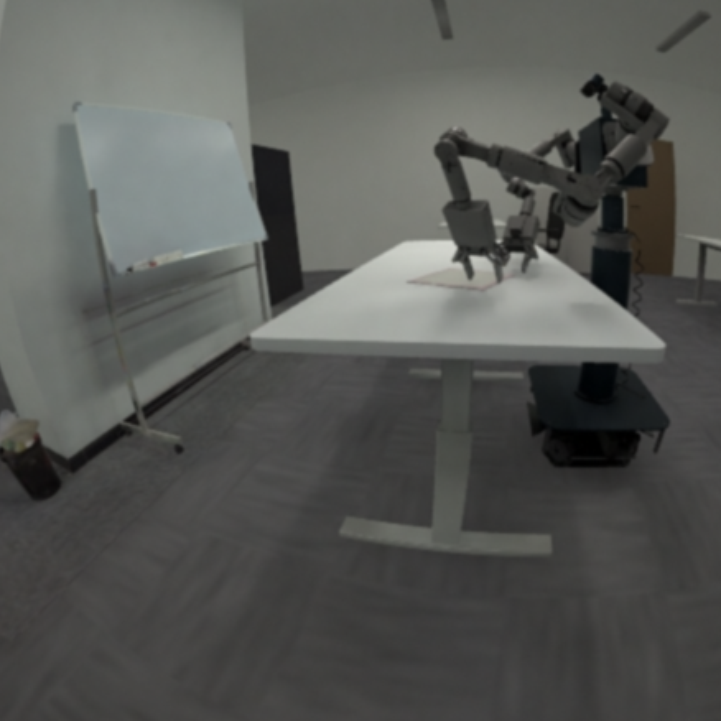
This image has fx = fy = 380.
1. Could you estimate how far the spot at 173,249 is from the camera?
Approx. 1.63 meters
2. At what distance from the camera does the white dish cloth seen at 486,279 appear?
Approx. 0.94 meters
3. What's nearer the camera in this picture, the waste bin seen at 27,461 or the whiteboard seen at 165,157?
The waste bin
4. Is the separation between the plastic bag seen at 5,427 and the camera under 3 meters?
Yes
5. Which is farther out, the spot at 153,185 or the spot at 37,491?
The spot at 153,185
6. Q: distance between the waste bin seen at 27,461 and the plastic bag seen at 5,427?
Approx. 0.19 meters
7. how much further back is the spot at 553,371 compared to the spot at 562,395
Approx. 0.20 meters
